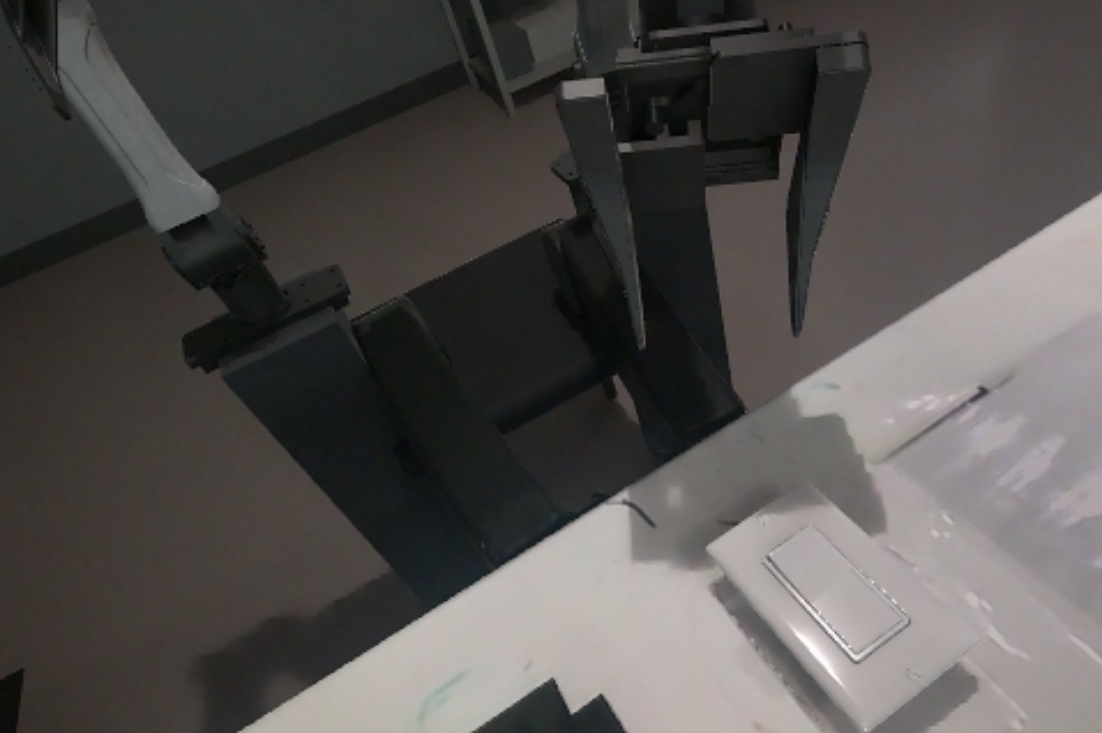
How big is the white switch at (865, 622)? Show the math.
Physical span ≈ 10.9 cm
Edge pixels: (765, 505), (922, 688)
Span in pixels = √((922 - 765)² + (688 - 505)²) = 241 px
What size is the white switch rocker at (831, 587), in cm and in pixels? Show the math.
Physical span ≈ 5.9 cm
Edge pixels: (787, 539), (878, 638)
Span in pixels = √((878 - 787)² + (638 - 539)²) = 134 px
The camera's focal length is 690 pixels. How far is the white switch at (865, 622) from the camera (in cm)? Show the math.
Distance from the camera = focal length × physical span / span in pixels = 690 × 10.9 / 241 = 31.2 cm
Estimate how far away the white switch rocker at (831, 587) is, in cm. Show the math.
Distance from the camera = focal length × physical span / span in pixels = 690 × 5.9 / 134 = 30.4 cm
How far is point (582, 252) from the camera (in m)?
0.925
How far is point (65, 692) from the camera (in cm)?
134.3
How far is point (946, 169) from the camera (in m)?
1.864
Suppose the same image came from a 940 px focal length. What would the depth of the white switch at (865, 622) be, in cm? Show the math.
Distance from the camera = focal length × physical span / span in pixels = 940 × 10.9 / 241 = 42.5 cm
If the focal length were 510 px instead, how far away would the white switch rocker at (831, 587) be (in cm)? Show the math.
Distance from the camera = focal length × physical span / span in pixels = 510 × 5.9 / 134 = 22.5 cm
